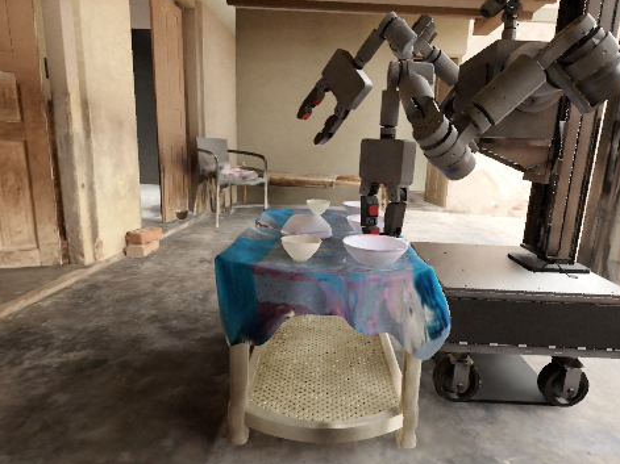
How much deeper does the brick at (145,232) sit in the image than the cream container at (292,245)?
1. 1.7 m
2. 0.9 m
1. 1.7 m

How much deeper does the spot at pixel (161,304) sit in the image than the spot at pixel (67,371)?
1. 0.3 m
2. 0.5 m
3. 0.1 m
2. 0.5 m

How much deeper does the spot at pixel (600,371) sit in the image than the spot at pixel (492,459)?
1. 0.3 m
2. 0.9 m
3. 0.6 m
4. 0.4 m
4. 0.4 m

